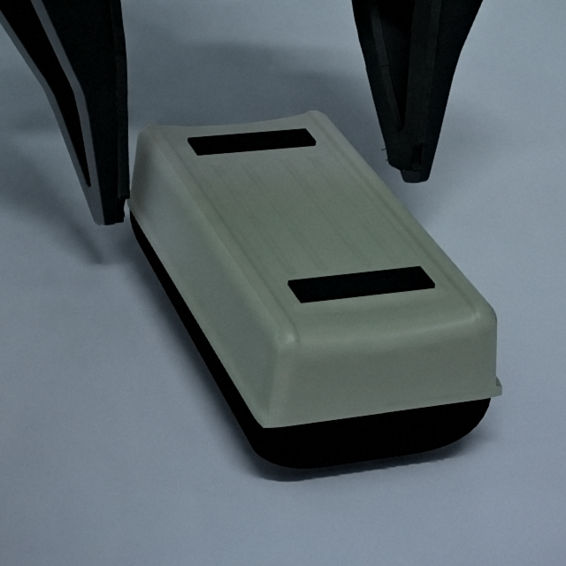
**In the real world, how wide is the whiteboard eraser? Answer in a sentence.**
The whiteboard eraser is roughly 5.7 cm across.

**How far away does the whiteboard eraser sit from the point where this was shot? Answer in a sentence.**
The range from the camera to the whiteboard eraser is 43.4 cm.

